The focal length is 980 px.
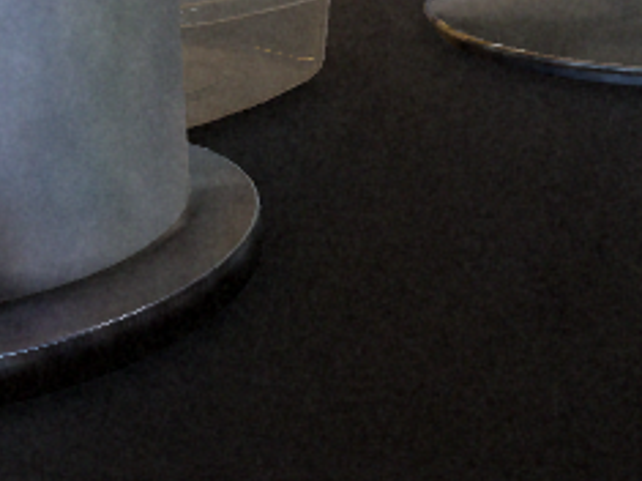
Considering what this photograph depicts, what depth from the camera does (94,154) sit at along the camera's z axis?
27.4 centimetres

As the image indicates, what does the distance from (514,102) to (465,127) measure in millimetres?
42

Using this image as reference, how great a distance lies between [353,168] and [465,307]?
0.376ft

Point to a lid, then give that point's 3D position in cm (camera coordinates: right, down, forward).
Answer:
(629, 1), at (16.7, -13.0, 51.5)

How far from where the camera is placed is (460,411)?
0.25 meters

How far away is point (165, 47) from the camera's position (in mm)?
292

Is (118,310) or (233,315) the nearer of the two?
(118,310)

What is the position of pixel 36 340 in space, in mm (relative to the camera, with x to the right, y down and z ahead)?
(-69, 25, 259)

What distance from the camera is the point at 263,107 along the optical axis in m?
0.46

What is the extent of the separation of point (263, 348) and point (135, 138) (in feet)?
0.23

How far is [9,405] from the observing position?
10.34 inches

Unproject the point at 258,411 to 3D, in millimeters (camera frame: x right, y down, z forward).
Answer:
(-15, 43, 254)

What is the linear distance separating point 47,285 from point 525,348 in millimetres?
131

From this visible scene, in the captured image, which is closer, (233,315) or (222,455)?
(222,455)

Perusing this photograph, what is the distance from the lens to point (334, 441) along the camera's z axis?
0.24 meters

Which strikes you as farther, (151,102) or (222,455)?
(151,102)

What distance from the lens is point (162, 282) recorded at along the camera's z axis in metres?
0.28

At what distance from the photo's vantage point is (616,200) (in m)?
0.36
